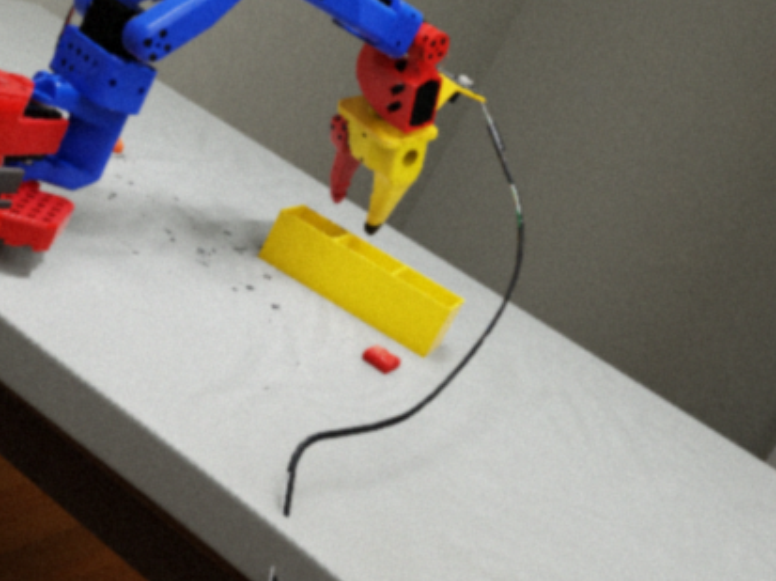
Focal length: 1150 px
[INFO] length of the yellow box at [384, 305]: 14.6 centimeters
